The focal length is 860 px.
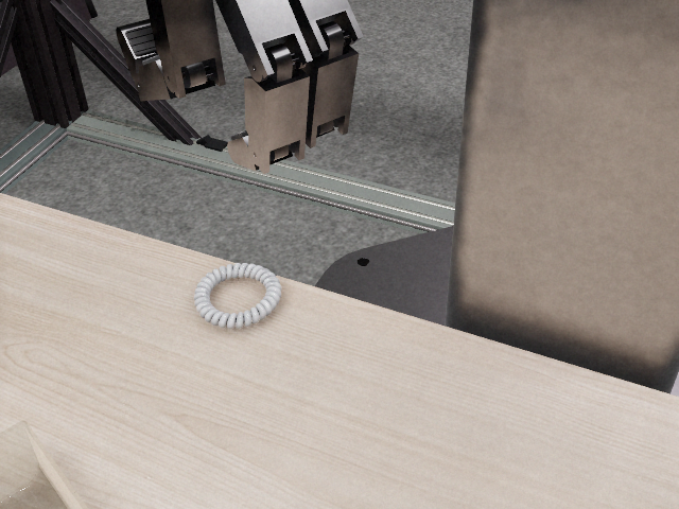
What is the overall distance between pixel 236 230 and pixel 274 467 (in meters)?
1.12

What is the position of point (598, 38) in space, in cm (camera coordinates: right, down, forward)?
(11.3, -9.4, 37.6)

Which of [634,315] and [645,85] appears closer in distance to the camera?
[645,85]

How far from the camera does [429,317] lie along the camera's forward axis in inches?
32.25

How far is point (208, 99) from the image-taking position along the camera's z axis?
187.0cm

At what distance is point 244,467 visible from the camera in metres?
0.44

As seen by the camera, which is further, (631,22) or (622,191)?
(622,191)

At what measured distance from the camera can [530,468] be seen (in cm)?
43.8

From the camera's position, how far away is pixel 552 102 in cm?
40.5

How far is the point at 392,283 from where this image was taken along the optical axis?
33.64 inches

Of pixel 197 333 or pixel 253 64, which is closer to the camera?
pixel 253 64

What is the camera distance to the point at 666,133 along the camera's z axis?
0.39m

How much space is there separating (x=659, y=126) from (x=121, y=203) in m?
1.34

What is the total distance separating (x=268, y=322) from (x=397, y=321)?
77 mm

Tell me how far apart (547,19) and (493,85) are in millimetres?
44

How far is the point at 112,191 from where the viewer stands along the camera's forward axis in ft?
5.37

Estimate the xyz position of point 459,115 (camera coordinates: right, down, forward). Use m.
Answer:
(0.251, -0.291, 1.803)
